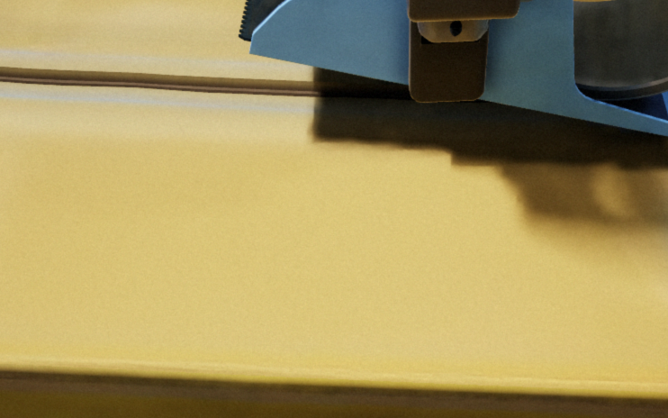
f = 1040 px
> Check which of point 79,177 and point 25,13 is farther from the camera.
Point 25,13.
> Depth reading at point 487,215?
30.8 cm.
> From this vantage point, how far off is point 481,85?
30.3 cm.
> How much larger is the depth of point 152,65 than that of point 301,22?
5.5 cm.
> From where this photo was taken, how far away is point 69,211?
29.7 cm.
